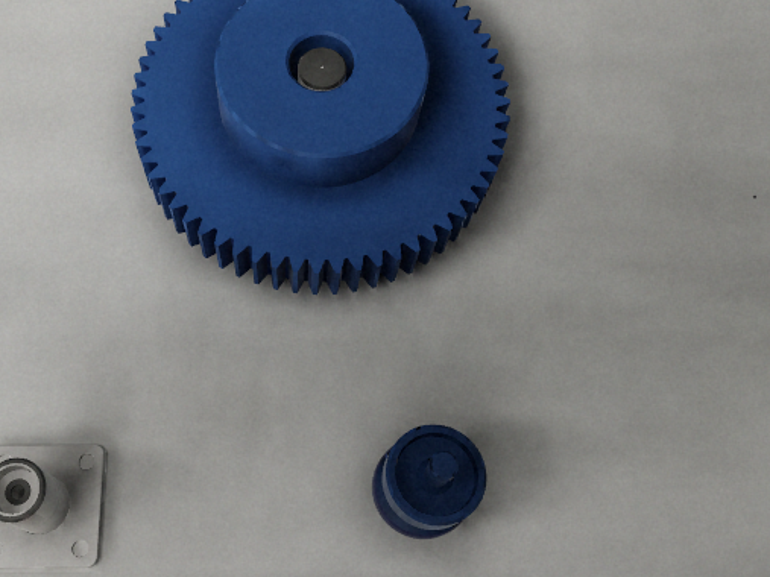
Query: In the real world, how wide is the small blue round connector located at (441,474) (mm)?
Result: Best guess: 13 mm.
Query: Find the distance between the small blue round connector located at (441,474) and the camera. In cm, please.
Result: The depth is 12.0 cm.
